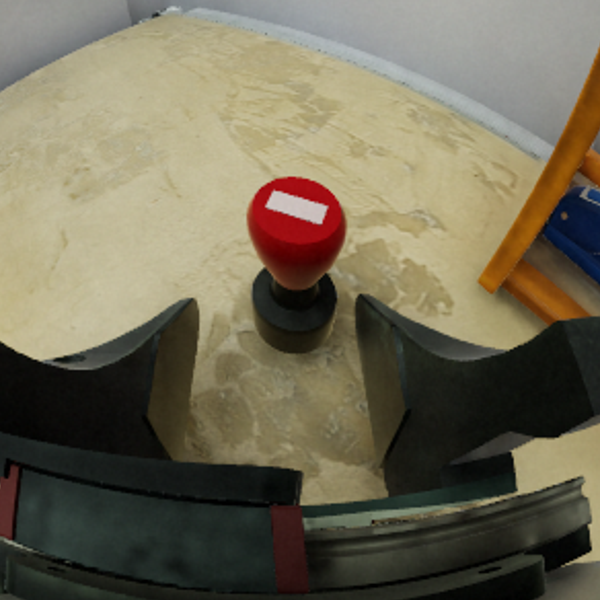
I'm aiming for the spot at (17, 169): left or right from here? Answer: Left.
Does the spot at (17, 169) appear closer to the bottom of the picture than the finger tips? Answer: No.
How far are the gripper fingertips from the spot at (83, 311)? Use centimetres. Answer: 11.1 cm.
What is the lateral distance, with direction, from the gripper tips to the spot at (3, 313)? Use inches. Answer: 6.5 in to the left.
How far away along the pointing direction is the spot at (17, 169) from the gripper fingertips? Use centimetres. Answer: 15.7 cm.
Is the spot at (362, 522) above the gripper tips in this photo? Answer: No.
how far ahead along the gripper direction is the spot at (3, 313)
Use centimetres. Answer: 1.4 cm.
